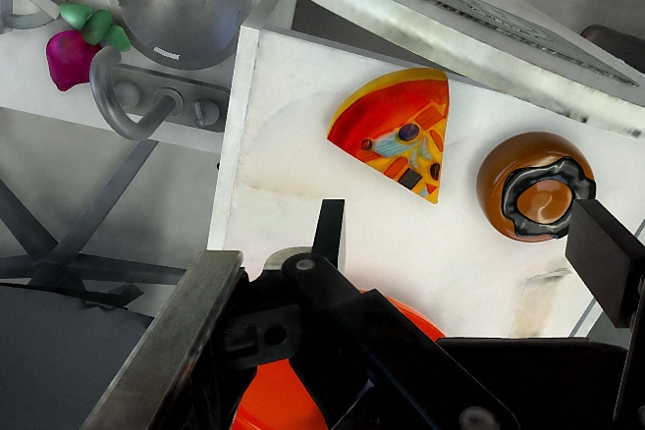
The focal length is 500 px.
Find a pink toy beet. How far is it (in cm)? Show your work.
Location: (70, 48)
Opposite edges: (48, 65), (110, 13)
Span in pixels = sqrt((110 - 48)^2 + (65 - 13)^2) = 81 px
Actual span: about 9.3 cm
Depth = focal length * actual span / span in pixels = 500 * 9.3 / 81 = 57.4 cm
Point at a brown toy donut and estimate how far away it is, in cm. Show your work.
Location: (533, 172)
Opposite edges: (498, 232), (568, 140)
Span in pixels = sqrt((568 - 498)^2 + (232 - 140)^2) = 116 px
Actual span: about 5.9 cm
Depth = focal length * actual span / span in pixels = 500 * 5.9 / 116 = 25.4 cm
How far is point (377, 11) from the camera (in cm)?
19.7
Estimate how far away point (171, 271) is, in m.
1.22
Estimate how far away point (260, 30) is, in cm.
23.5
